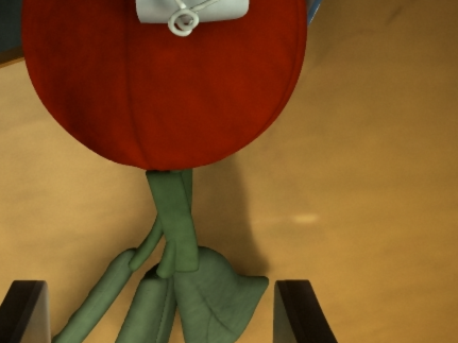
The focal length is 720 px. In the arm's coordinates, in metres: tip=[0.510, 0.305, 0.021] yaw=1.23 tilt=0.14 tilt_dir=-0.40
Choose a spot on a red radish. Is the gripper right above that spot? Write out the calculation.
Red radish: at (125, 19)
Going straight down, the gripper lands at: (166, 217)
Gap right in the image ≈ -0.009 m
Gap up in the image ≈ 0.059 m
Image right, in the arm's axes = (cos(yaw), sin(yaw)) = (cos(1.23), sin(1.23)) = (0.334, 0.942)
Image up, in the arm's axes = (-sin(yaw), cos(yaw)) = (-0.942, 0.334)
Move = gap right × image right + gap up × image up = -0.009 × (0.334, 0.942) + 0.059 × (-0.942, 0.334) = (-0.059, 0.011) m
Target = tip + move = (0.510, 0.305) + (-0.059, 0.011) = (0.451, 0.316) m
Distance to move = √((-0.059)² + 0.011²) = 0.060 m
Lined up (within 0.02 m)? 0.060 ≥ 0.02, so no
